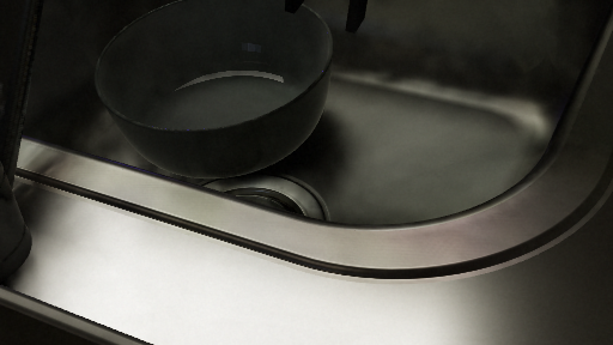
[request] If I drew a straight line from the bowl @ (189, 77) to point (611, 169), how long would it be in metres? A rough figure will do. Answer in JSON.
[reply] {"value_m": 0.41}
[request] Is the bowl @ (189, 77) less than 0.3 m out from the lens? Answer in JSON.
[reply] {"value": false}
[request] Figure out whether point (376, 325) or point (611, 169) is nearer the camera. Answer in JSON.
[reply] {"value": "point (376, 325)"}
[request] Depth-wise, point (59, 302) or point (83, 31): which comes first? Answer in JSON.
[reply] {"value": "point (59, 302)"}
[request] the depth at point (485, 42) in metres? A rough figure will do. Answer in JSON.
[reply] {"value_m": 0.66}
[request] How far is point (59, 302) located from point (485, 42) in metres? A rough figure will do. Answer in JSON.
[reply] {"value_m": 0.43}
[request] Point (431, 268) from point (316, 73), distance in metres? A rough figure will do. Answer in JSON.
[reply] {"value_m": 0.35}
[request] Is point (431, 268) or point (316, 73) the nearer one? Answer in JSON.
[reply] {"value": "point (431, 268)"}
